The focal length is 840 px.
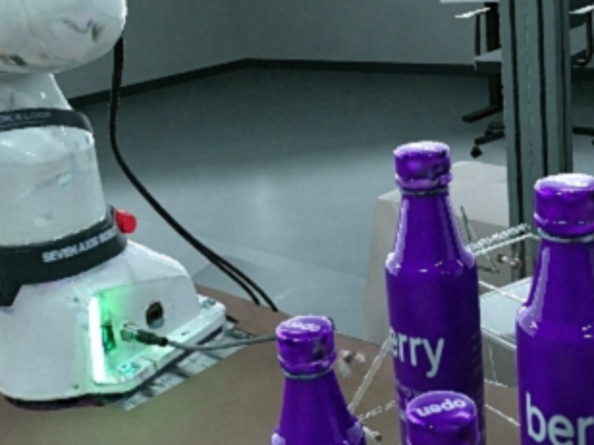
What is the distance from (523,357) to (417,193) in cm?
10.0

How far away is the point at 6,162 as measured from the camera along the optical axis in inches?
27.33

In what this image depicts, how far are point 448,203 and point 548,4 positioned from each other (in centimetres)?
59.0

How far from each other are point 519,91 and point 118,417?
0.586m

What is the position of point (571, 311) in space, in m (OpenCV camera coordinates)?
(0.113, 0.036, 0.346)

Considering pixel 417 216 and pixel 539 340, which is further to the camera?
pixel 417 216

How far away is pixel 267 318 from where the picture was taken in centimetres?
88.3

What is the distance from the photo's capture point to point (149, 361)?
778 mm

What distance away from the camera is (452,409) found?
0.331 metres

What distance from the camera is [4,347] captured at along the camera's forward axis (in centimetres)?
75.7

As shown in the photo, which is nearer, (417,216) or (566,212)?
(566,212)

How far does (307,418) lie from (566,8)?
0.697 meters

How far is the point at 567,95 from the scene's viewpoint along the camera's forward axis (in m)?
0.976

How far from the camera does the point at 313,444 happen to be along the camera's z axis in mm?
417

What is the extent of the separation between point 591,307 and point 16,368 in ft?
1.823

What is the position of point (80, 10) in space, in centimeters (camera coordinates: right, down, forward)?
(-16.0, -15.7, 61.9)

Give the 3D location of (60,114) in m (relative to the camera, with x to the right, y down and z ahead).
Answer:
(-0.204, -0.093, 0.728)

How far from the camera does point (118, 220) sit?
2.587 feet

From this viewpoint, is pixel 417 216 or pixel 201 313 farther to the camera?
pixel 201 313

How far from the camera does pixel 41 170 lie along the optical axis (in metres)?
0.702

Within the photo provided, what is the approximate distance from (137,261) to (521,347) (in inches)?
19.42

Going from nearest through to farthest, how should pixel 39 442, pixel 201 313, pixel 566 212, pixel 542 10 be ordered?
1. pixel 566 212
2. pixel 39 442
3. pixel 201 313
4. pixel 542 10

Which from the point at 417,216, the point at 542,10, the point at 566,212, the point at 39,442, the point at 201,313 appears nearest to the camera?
the point at 566,212
